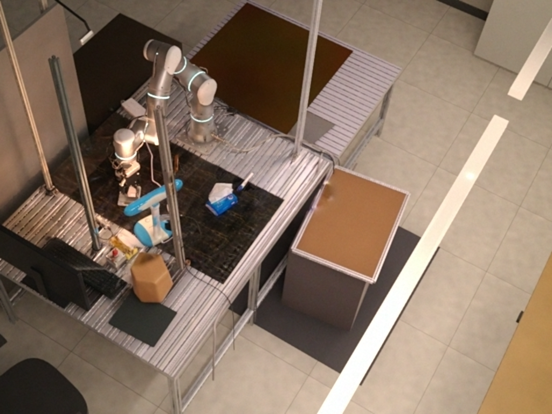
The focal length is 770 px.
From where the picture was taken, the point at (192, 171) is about 4.15 meters away.
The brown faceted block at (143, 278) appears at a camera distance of 3.56 meters.
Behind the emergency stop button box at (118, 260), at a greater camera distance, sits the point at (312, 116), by 0.85 meters.
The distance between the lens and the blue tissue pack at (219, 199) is 4.00 meters.
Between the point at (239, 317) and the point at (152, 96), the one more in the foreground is the point at (152, 96).
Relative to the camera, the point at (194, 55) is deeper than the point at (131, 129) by 1.13 meters.
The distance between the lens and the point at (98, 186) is 4.06 meters.
